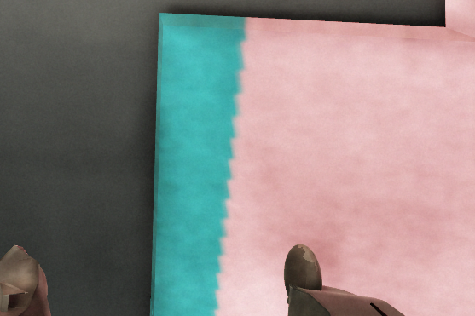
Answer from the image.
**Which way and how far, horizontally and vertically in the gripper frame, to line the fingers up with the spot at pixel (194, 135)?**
Right: 5 millimetres, up: 14 millimetres.

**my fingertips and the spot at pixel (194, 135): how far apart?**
26 millimetres.

